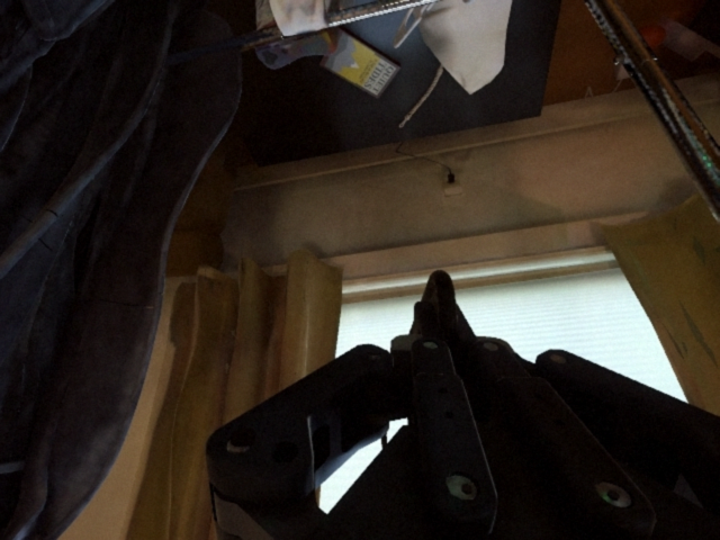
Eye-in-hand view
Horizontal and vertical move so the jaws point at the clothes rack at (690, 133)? right by 22.2 centimetres, up by 7.9 centimetres
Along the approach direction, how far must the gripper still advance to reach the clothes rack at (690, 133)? 17.6 centimetres
